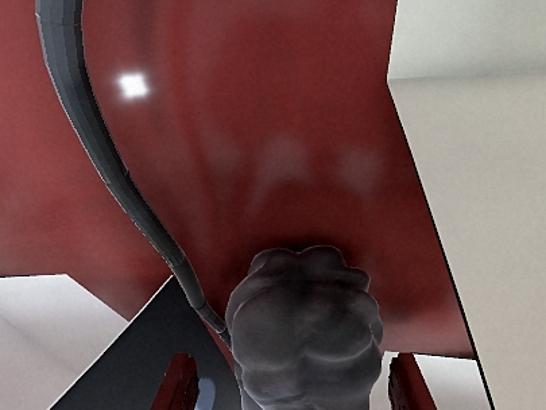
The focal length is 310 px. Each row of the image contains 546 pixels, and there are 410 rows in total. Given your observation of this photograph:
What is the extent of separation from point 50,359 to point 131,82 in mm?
204

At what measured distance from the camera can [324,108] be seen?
0.07m

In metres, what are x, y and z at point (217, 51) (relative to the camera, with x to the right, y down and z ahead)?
(-0.012, -0.035, 0.064)

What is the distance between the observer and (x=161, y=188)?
3.90 inches

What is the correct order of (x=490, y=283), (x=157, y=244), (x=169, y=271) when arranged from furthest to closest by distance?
(x=169, y=271) > (x=157, y=244) > (x=490, y=283)

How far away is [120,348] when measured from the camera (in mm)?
126

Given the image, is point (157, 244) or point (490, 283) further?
point (157, 244)

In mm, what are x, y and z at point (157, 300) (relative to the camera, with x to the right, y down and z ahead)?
(-43, 32, 132)

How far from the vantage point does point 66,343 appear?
0.20 metres

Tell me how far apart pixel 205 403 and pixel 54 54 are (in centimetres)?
18.9

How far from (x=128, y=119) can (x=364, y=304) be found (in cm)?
7.9

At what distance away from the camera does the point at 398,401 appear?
0.11 m

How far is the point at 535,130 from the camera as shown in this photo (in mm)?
45

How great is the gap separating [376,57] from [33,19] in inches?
2.95

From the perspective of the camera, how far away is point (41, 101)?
0.267 feet

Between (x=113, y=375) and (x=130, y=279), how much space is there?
1.27 inches

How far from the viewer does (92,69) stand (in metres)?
0.07

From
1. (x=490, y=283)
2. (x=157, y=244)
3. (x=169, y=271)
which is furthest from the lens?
(x=169, y=271)

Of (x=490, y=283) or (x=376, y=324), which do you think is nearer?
(x=490, y=283)

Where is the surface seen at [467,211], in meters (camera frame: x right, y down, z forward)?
(0.024, 0.000, 0.038)

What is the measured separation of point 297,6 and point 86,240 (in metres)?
0.11

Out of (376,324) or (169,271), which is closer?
(376,324)

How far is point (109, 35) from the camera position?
0.07 metres
